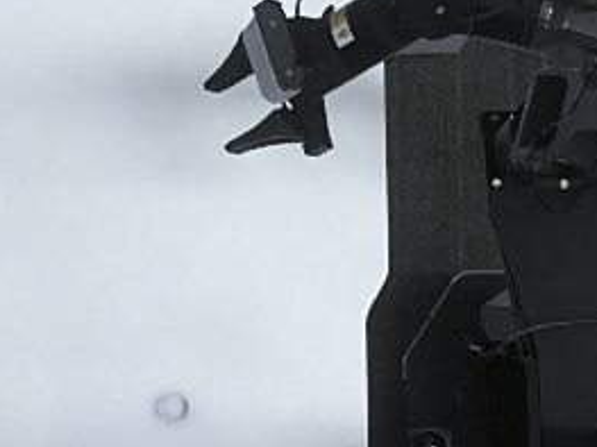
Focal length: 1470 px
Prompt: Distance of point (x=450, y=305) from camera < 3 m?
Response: Yes.

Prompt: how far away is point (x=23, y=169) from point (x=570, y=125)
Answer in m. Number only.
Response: 0.58

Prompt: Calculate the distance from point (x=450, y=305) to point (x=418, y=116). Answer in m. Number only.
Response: 0.35

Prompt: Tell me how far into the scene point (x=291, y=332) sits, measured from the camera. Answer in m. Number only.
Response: 1.56

